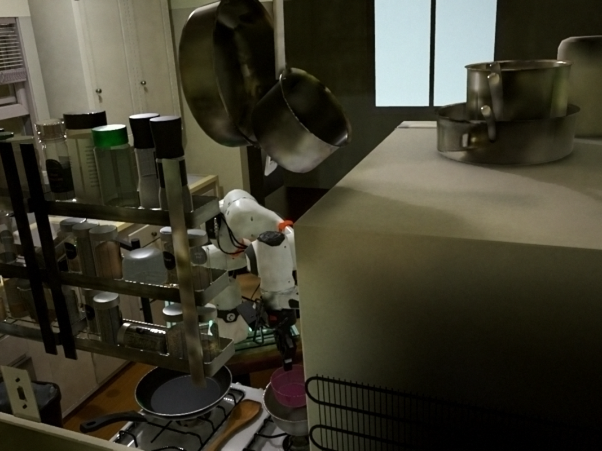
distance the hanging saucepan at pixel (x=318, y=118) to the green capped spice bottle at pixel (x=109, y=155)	373mm
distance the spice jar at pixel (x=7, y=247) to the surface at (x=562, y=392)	934mm
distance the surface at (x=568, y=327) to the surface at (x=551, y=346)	36mm
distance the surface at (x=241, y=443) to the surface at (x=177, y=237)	820mm
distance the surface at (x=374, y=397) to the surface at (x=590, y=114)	723mm
